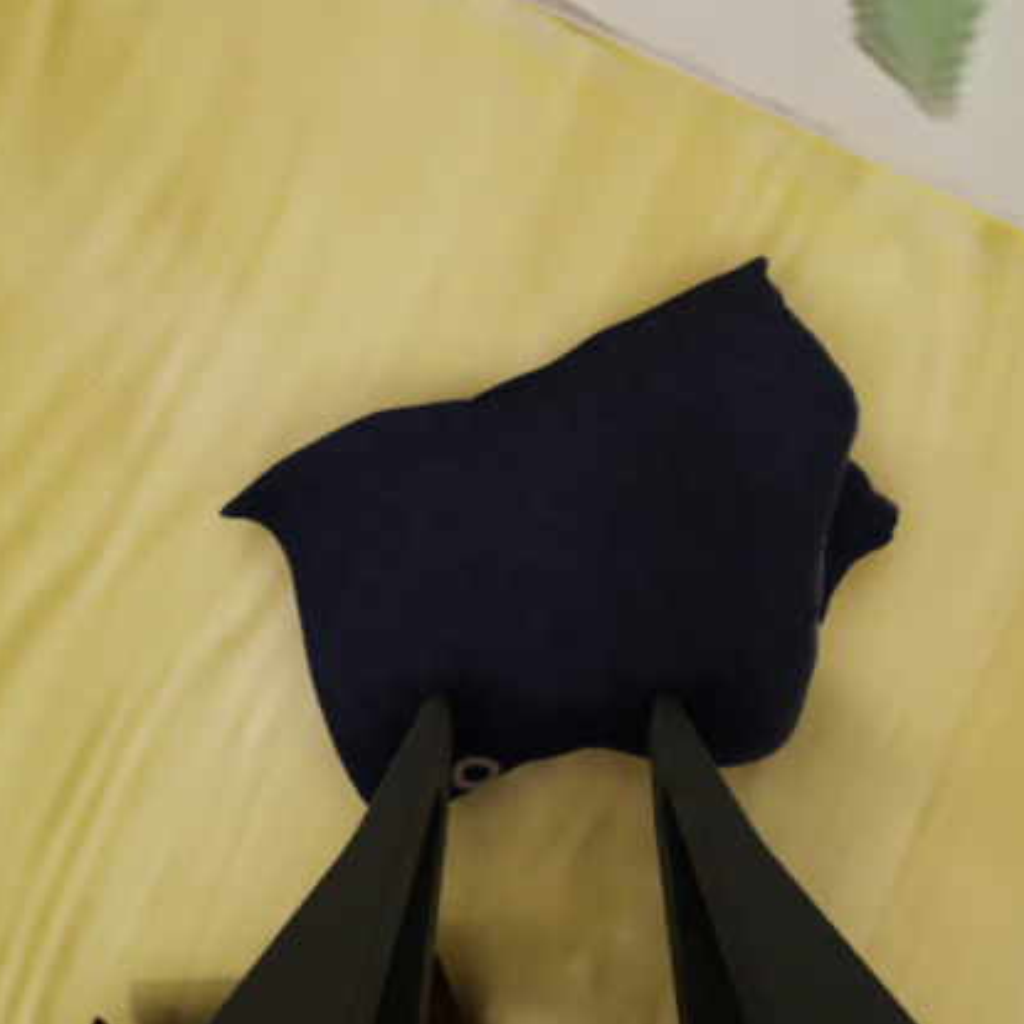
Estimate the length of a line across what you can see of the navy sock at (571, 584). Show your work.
Real span: about 11.8 cm
Opposite edges: (313, 688), (861, 468)
Span in pixels = sqrt((861 - 313)^2 + (688 - 468)^2) = 591 px
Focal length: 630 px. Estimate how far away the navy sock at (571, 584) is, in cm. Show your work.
Distance from the camera = focal length * real span / span in pixels = 630 * 11.8 / 591 = 12.6 cm
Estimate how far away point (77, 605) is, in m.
0.144
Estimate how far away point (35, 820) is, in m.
0.147
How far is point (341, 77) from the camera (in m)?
0.137
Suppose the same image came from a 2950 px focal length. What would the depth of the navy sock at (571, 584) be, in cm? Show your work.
Distance from the camera = focal length * real span / span in pixels = 2950 * 11.8 / 591 = 58.9 cm
